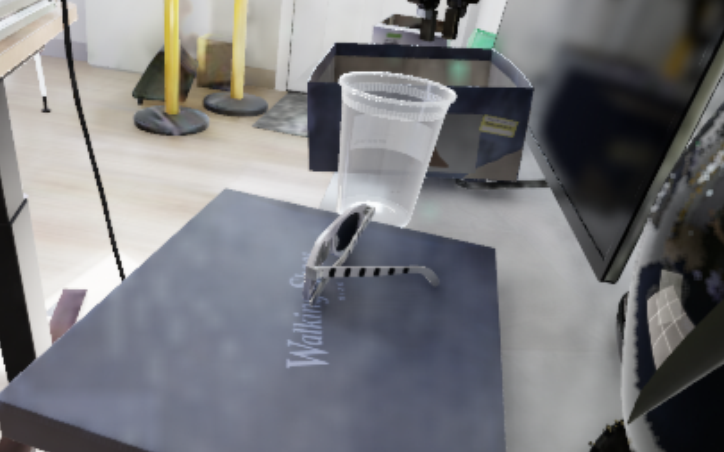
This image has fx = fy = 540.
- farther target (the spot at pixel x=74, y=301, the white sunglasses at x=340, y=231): the spot at pixel x=74, y=301
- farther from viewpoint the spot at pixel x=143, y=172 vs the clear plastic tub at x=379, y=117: the spot at pixel x=143, y=172
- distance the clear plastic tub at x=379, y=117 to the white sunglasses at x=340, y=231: 5.1in
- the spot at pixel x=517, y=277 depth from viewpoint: 21.3in
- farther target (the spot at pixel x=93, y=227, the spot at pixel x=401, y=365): the spot at pixel x=93, y=227
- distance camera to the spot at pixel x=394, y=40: 38.9in
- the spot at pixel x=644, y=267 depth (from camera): 9.4in
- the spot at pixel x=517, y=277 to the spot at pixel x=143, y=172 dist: 71.6in
